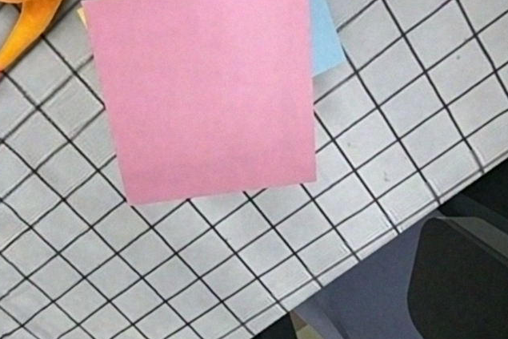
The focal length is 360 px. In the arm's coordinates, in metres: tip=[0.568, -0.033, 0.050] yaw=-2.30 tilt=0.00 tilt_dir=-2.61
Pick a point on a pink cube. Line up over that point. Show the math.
Pink cube: at (173, 108)
Where the gripper would land: (193, 159)
Gap right in the picture: about -0.007 m
Gap up in the picture: about 0.018 m
Picture right, in the arm's axes = (cos(yaw), sin(yaw)) = (cos(-2.30), sin(-2.30)) = (-0.666, -0.746)
Picture up, in the arm's axes = (-sin(yaw), cos(yaw)) = (0.746, -0.666)
Move = gap right * picture right + gap up * picture up = -0.007 * (-0.666, -0.746) + 0.018 * (0.746, -0.666) = (0.018, -0.007) m
New position = tip + move = (0.568, -0.033) + (0.018, -0.007) = (0.586, -0.040) m
Distance to move = sqrt(0.018^2 + (-0.007)^2) = 0.019 m
Lined up to begin with (within 0.02 m)? 0.019 < 0.02, so yes
